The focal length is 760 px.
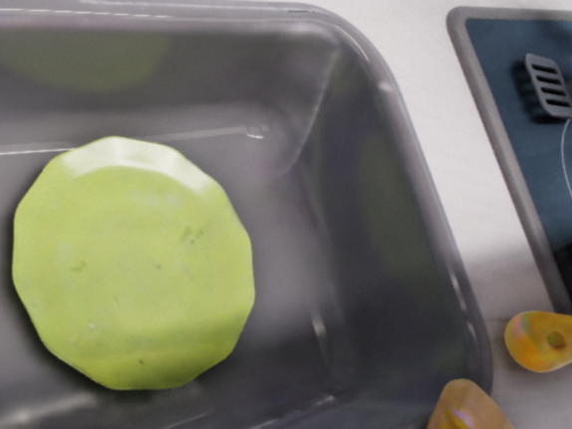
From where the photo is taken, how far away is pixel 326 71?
32.3 centimetres

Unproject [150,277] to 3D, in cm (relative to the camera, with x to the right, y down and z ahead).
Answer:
(-5.3, 2.5, 29.4)

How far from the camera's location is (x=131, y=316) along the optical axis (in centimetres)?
28.4

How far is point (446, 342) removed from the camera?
11.76 inches

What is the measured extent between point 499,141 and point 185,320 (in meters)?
0.16

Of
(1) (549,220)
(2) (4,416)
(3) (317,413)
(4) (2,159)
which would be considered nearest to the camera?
(2) (4,416)

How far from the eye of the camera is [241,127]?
34.6 cm

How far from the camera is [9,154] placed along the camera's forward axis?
282 mm

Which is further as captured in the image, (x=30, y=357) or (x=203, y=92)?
(x=203, y=92)

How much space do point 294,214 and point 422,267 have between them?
0.225 ft

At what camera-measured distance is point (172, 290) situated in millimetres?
297

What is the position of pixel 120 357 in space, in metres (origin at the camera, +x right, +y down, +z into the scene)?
(-0.060, 0.052, 0.275)

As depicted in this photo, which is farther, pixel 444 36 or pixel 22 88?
pixel 444 36

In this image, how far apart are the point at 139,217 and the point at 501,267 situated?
0.15 metres

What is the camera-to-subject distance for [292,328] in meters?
0.33

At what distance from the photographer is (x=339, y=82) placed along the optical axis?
12.72 inches

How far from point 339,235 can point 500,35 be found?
0.440ft
